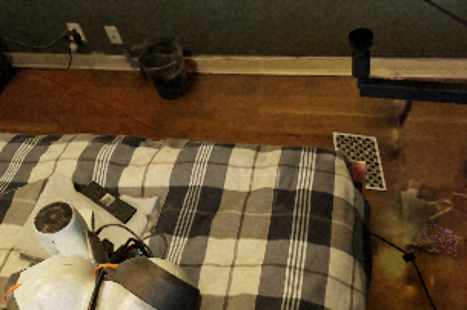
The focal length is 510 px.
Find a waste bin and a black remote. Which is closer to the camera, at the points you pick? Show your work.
Waste bin: at (174, 77), depth ≈ 256.9 cm
Black remote: at (94, 191), depth ≈ 145.6 cm
Comparison: 145.6 < 256.9
Closer: black remote
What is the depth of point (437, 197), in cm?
200.9
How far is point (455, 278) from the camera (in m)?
1.775
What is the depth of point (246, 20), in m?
2.497
